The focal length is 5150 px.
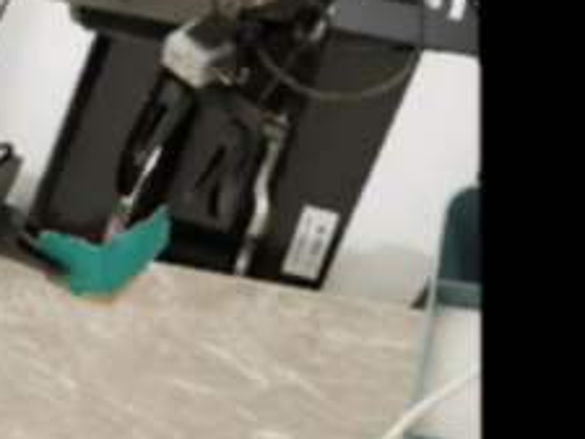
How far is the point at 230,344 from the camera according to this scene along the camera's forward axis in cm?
411.6

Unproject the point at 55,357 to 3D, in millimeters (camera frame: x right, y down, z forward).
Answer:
(-189, 110, 4115)

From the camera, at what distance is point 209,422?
13.385 ft

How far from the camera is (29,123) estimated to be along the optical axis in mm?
4966

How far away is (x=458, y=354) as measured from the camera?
3.936 meters

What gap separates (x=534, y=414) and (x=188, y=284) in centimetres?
101.8

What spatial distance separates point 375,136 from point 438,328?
3.534 feet

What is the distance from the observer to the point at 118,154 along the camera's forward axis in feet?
16.443

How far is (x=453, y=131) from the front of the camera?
16.234ft

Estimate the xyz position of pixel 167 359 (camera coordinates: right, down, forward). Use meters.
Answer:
(-0.100, 0.112, 4.111)

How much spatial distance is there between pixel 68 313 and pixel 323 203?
869mm

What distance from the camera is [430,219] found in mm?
4899

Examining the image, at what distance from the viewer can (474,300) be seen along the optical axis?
394.5 cm

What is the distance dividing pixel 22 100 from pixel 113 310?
0.870m

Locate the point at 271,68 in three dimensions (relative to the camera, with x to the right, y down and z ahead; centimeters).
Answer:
(-1.6, -11.7, 399.8)

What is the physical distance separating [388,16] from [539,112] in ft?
4.996

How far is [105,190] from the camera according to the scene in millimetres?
4991
